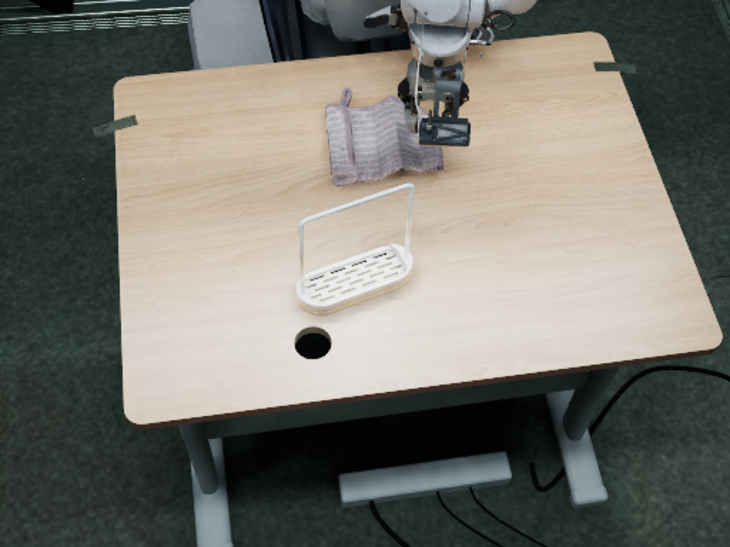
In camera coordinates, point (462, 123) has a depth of 4.4ft.
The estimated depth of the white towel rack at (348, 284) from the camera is 4.5ft.
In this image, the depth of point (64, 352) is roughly 6.8ft.
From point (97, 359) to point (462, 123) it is 3.4ft.
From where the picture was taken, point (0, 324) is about 6.9ft away.
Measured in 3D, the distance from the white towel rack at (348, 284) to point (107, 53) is 4.6ft.
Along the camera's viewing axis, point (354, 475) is 6.2ft out.
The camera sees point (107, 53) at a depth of 8.2ft.
